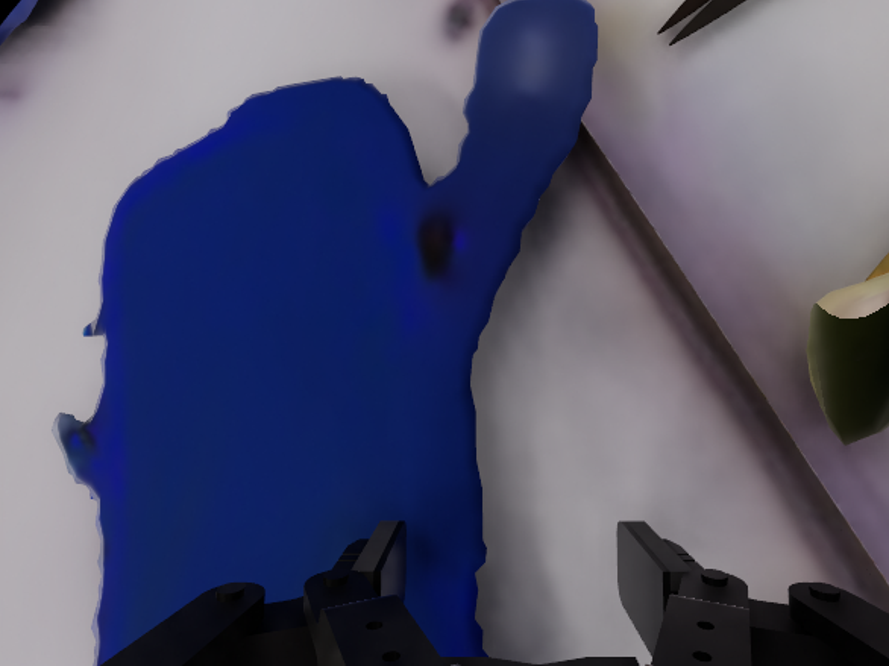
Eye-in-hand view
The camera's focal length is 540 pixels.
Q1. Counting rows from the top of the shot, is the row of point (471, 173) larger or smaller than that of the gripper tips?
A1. smaller

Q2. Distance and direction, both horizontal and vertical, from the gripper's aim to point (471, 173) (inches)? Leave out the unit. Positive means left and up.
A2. 0.5, 4.4

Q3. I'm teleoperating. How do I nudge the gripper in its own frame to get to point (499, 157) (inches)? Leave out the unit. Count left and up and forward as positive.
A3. 0.1, 4.6, 0.3

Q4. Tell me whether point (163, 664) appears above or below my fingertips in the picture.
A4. below

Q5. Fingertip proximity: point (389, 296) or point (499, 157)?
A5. point (389, 296)

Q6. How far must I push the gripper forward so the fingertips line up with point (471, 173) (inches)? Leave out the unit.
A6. 0.4

